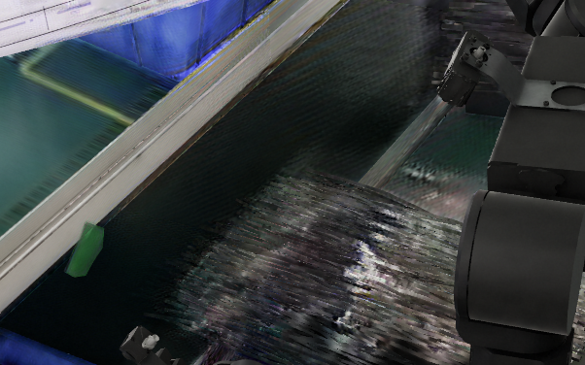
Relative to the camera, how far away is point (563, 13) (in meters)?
1.728

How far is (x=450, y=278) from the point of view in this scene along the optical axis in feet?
7.089

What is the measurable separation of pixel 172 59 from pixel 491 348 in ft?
2.325

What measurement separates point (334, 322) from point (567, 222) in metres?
0.770

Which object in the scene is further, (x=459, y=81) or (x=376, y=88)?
(x=376, y=88)

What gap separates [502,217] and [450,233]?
0.856 m

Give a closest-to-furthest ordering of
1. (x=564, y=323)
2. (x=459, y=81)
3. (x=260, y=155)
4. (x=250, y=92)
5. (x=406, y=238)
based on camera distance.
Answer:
(x=564, y=323)
(x=459, y=81)
(x=406, y=238)
(x=260, y=155)
(x=250, y=92)

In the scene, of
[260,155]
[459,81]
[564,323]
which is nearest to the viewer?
[564,323]

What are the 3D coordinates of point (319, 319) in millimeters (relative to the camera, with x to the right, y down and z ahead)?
(36, 186, 2136)

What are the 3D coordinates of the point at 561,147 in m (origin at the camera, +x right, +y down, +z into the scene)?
(0.256, -0.034, 1.504)

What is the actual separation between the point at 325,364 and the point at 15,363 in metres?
0.440

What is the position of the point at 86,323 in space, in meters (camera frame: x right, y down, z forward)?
(-0.297, 0.203, 2.271)

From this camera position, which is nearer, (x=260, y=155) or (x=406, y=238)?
(x=406, y=238)

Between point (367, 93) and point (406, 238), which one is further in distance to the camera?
point (367, 93)

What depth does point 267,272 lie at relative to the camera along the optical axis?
222.2 centimetres

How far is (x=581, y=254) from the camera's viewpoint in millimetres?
1457

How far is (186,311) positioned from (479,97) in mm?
706

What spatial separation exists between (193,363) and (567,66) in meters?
0.781

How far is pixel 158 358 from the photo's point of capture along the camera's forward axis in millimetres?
1638

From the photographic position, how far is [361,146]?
8.564ft

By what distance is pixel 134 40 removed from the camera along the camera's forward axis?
6.616 feet

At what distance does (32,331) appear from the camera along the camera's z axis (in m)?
2.266

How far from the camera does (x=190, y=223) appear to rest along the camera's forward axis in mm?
2462
